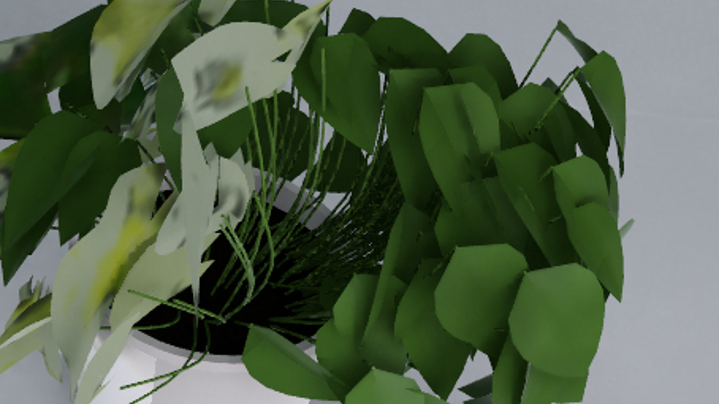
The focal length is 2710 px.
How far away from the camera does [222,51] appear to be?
1283 mm

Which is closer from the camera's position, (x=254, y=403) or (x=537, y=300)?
(x=537, y=300)

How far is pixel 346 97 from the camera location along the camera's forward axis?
139.4 cm

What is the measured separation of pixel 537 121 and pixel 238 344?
0.671 feet

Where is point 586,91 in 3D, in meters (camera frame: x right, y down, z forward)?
(0.121, -0.059, 1.445)

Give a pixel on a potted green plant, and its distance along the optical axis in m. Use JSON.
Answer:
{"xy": [239, 293], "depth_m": 1.504}

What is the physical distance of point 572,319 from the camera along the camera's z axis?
138.4 cm

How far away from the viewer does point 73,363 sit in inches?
51.37

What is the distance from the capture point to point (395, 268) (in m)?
1.40

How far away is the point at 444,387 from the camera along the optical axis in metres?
1.44

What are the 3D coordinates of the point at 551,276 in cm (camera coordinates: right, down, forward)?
(9.7, 3.8, 136.9)

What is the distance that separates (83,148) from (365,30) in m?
0.17

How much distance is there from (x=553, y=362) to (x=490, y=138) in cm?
11.9

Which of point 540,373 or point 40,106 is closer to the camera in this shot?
point 540,373

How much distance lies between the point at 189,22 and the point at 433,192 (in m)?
0.18

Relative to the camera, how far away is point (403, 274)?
1403 mm

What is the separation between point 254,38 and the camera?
51.06 inches
